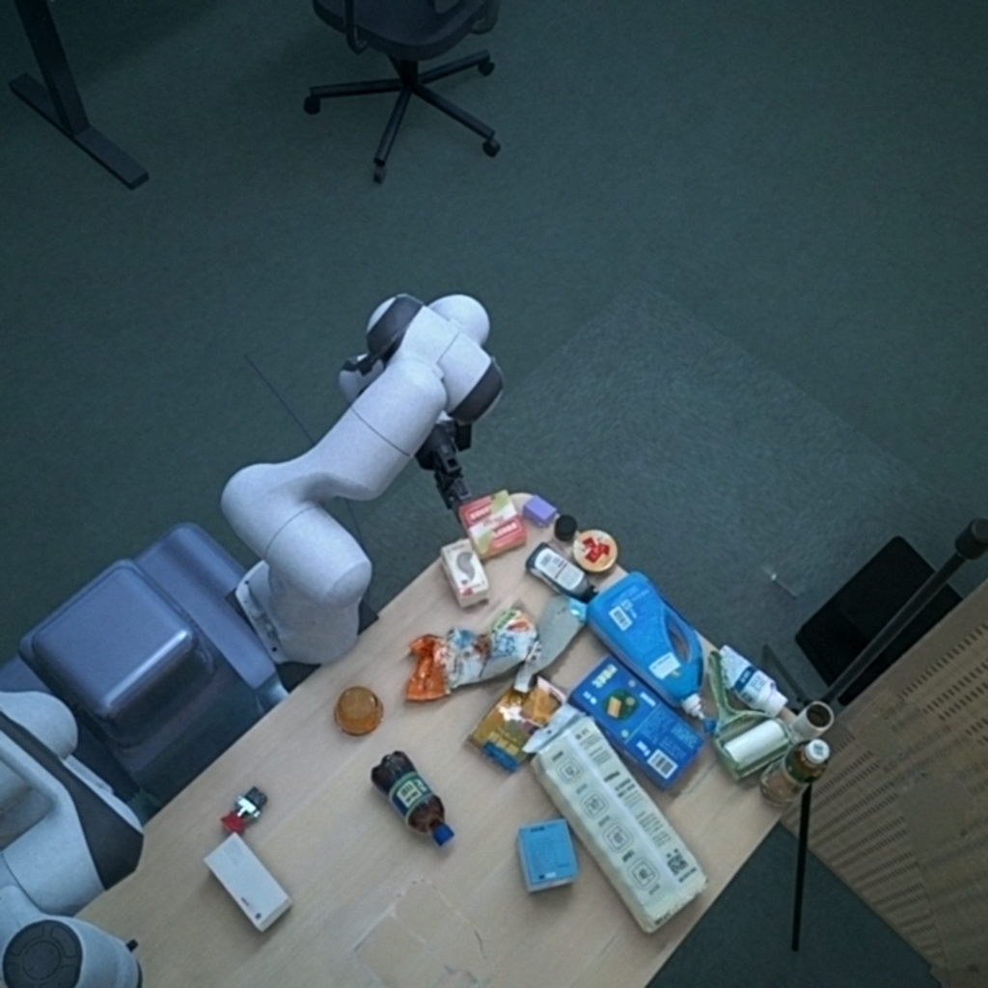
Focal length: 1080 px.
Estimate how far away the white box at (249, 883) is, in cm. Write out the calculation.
Physical size ≈ 13.4 cm
Opposite edges: (218, 846), (277, 917)
Size in the image = √((277 − 218)² + (917 − 846)²) = 92 px
Distance = focal length × physical size / size in the image = 1080 × 13.4 / 92 = 157.3 cm
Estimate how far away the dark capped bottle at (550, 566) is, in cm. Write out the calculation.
Physical size ≈ 11.3 cm
Opposite edges: (531, 552), (584, 592)
Size in the image = √((584 − 531)² + (592 − 552)²) = 66 px
Distance = focal length × physical size / size in the image = 1080 × 11.3 / 66 = 184.9 cm
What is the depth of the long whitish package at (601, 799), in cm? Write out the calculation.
Physical size ≈ 34.0 cm
Opposite edges: (546, 722), (679, 909)
Size in the image = √((679 − 546)² + (909 − 722)²) = 229 px
Distance = focal length × physical size / size in the image = 1080 × 34.0 / 229 = 160.3 cm
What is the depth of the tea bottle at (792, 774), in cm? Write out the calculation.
Physical size ≈ 5.6 cm
Opposite edges: (778, 759), (805, 788)
Size in the image = √((805 − 778)² + (788 − 759)²) = 40 px
Distance = focal length × physical size / size in the image = 1080 × 5.6 / 40 = 151.2 cm
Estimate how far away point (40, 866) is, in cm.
104.6
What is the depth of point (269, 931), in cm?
159.7
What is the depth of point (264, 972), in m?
1.571
